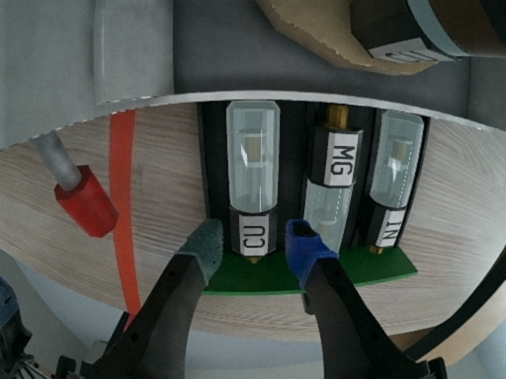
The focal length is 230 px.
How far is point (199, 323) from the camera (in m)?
0.228
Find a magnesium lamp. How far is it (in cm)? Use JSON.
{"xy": [340, 171], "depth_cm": 11.3}
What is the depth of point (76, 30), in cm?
2.8
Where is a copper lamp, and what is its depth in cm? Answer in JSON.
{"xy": [255, 116], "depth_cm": 10.2}
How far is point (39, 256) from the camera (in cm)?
19.3
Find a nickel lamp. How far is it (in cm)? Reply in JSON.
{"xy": [406, 135], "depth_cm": 10.6}
